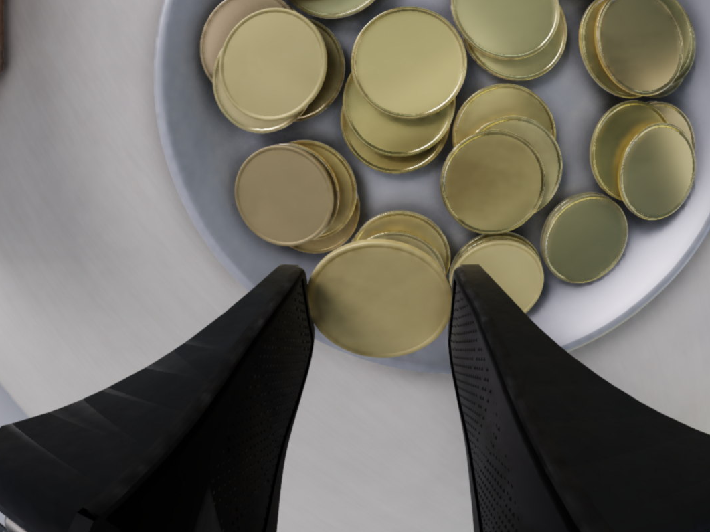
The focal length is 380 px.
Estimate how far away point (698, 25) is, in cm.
9.4
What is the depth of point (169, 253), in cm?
14.0
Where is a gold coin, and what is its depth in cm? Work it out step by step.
Position in the image: (405, 282)
Edges: (307, 298), (451, 298)
Size in pixels = 451 − 307 = 144 px
True size ≈ 3.3 cm
Distance from the camera = focal length × true size / size in pixels = 380 × 3.3 / 144 = 8.7 cm
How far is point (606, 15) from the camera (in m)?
0.090
